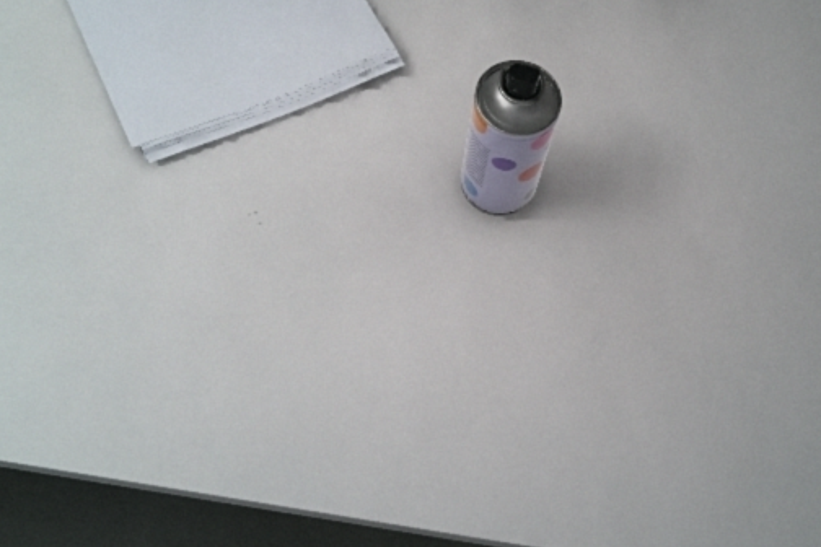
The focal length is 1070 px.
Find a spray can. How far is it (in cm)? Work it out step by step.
Location: (504, 147)
Edge pixels: (467, 130), (549, 146)
Size in the image = sqrt((549 - 467)**2 + (146 - 130)**2) = 84 px
Actual size ~ 5.8 cm
Distance = focal length * actual size / size in the image = 1070 * 5.8 / 84 = 73.9 cm
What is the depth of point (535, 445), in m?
0.749
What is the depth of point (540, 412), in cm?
76.0
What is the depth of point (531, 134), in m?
0.709
